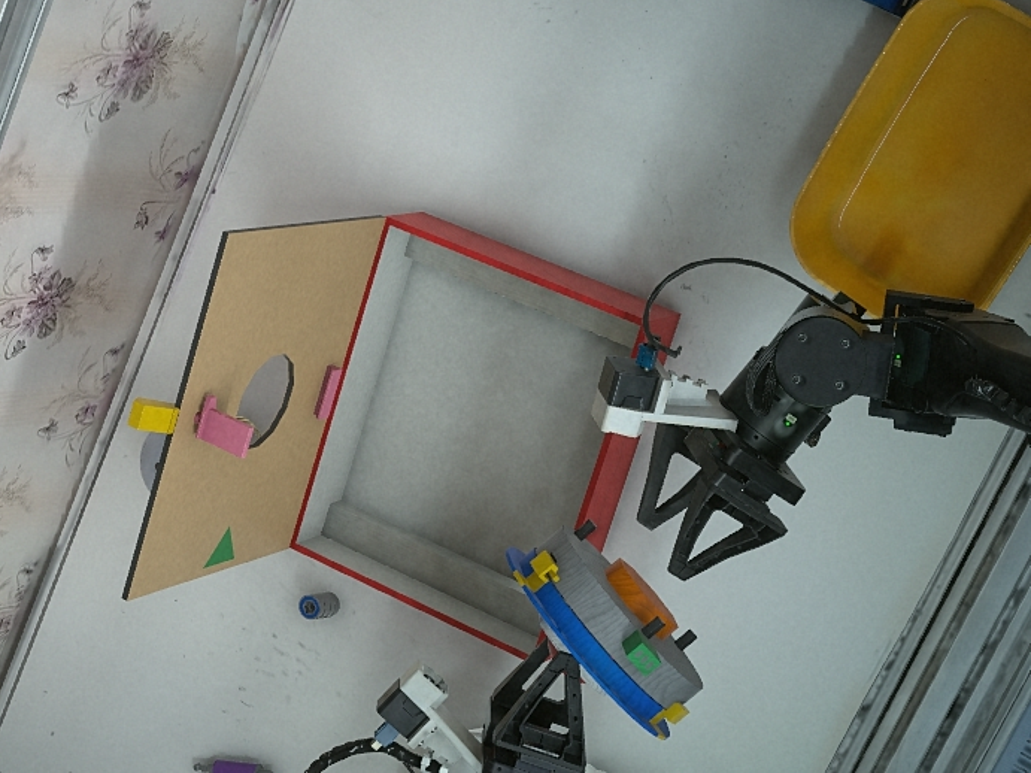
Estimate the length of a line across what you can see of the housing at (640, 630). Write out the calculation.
True span ≈ 14.9 cm
Edge pixels: (552, 534), (696, 692)
Apparent span = √((696 - 552)² + (692 - 534)²) = 214 px
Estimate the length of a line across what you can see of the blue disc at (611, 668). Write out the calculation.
True span ≈ 17.7 cm
Edge pixels: (505, 549), (669, 733)
Apparent span = √((669 - 505)² + (733 - 549)²) = 246 px
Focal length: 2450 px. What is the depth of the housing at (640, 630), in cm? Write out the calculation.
Depth = focal length × true span / apparent span = 2450 × 14.9 / 214 = 170.6 cm
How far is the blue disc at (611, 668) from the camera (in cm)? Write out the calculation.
Depth = focal length × true span / apparent span = 2450 × 17.7 / 246 = 176.3 cm
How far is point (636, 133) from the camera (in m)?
1.963
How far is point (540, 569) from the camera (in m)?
1.712
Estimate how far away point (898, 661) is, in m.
1.920
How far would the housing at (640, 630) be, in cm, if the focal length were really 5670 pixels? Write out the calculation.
Depth = focal length × true span / apparent span = 5670 × 14.9 / 214 = 394.8 cm
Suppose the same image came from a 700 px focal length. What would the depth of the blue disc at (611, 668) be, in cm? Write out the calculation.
Depth = focal length × true span / apparent span = 700 × 17.7 / 246 = 50.4 cm
